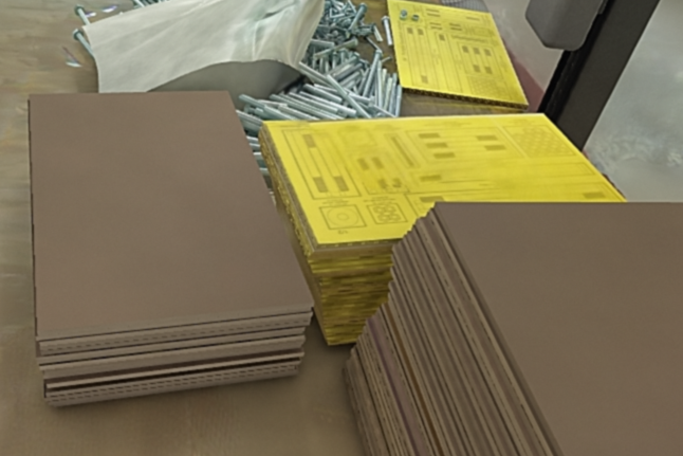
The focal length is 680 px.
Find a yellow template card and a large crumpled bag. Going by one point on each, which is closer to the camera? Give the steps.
Yellow template card: pixel (441, 40), depth ≈ 128.8 cm
Large crumpled bag: pixel (259, 36), depth ≈ 92.5 cm
Compare the depths: 92.5 < 128.8
Closer to the camera: large crumpled bag
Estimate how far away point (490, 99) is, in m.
1.147
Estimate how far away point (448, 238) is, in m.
0.569
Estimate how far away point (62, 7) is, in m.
1.213
